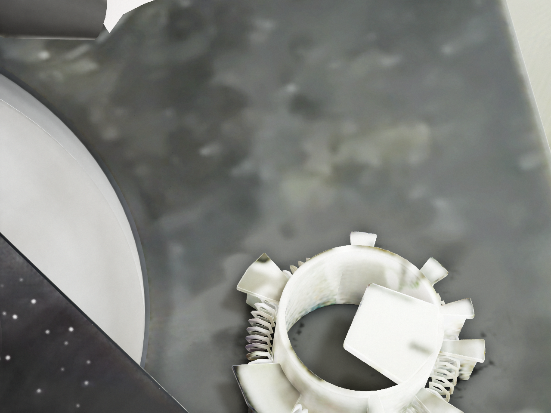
the spot at (459, 398) to the white ring seen at (407, 341) straight line (m) = 0.041
range to the spot at (300, 190) (m) = 0.449
the white ring seen at (407, 341) depth from viewpoint (m) = 0.388
camera proximity the spot at (224, 158) vs the spot at (531, 43) = spot at (224, 158)
